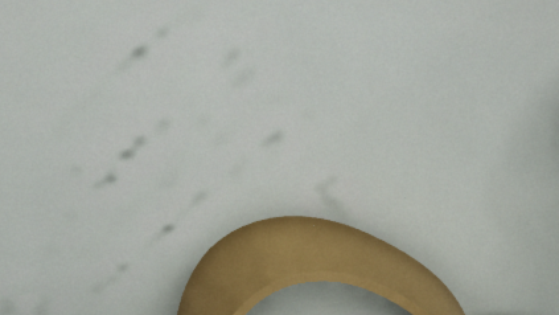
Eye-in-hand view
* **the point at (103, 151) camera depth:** 9.4 centimetres
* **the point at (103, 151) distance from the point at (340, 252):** 2.8 centimetres
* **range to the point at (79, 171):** 9.5 centimetres
